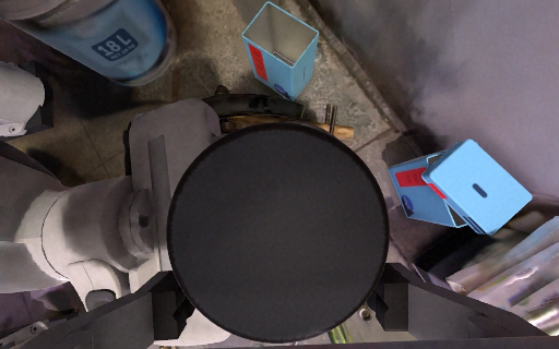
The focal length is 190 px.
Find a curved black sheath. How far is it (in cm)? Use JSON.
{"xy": [233, 103], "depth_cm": 41.3}
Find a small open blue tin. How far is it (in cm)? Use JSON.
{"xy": [286, 46], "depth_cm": 42.0}
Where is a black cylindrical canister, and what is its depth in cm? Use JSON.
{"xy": [272, 225], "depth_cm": 6.8}
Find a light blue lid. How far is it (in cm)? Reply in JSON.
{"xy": [477, 177], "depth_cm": 27.4}
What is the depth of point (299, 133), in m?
0.067
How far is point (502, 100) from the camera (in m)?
0.247
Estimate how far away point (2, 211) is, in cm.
13.2
